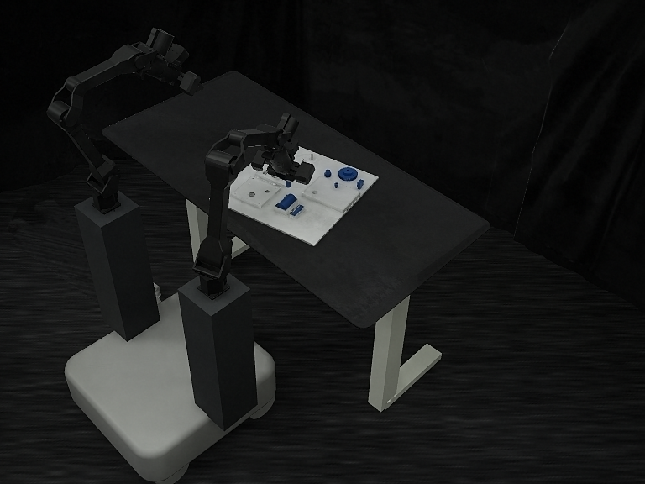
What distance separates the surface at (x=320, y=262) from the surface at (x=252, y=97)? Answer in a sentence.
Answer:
The surface at (x=252, y=97) lies at a distance from the surface at (x=320, y=262) of about 90 cm.
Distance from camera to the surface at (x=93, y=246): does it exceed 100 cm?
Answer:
yes
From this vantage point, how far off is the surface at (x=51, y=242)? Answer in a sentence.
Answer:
As far as I can tell, the surface at (x=51, y=242) is 330 cm from the camera.
